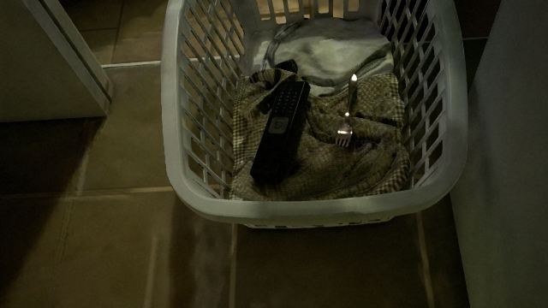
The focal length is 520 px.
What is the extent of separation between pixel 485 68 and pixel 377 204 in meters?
0.217

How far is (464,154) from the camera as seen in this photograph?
64.1 centimetres

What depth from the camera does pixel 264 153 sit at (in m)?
0.828

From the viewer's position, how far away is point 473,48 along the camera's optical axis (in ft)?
3.346

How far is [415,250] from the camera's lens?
84.5 centimetres

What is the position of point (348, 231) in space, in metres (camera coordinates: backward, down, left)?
(-0.873, 0.130, -0.125)

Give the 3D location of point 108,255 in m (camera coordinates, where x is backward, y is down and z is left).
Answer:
(-0.904, 0.176, 0.287)

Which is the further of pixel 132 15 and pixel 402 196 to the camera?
pixel 132 15

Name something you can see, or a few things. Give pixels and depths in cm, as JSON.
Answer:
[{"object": "fork", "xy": [342, 132], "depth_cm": 83.9}, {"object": "white laundry basket", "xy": [385, 209], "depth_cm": 62.0}]

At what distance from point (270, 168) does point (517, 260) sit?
0.372 m

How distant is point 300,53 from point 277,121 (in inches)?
8.32

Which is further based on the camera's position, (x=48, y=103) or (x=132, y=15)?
(x=132, y=15)

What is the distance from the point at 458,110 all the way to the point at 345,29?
1.413 feet

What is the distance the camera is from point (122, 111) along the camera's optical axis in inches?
41.26

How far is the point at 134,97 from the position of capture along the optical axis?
1.062 m

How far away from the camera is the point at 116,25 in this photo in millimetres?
1707

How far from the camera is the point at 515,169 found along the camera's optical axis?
1.846ft

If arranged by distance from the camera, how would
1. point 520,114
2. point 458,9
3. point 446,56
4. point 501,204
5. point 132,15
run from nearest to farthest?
point 520,114
point 501,204
point 446,56
point 458,9
point 132,15
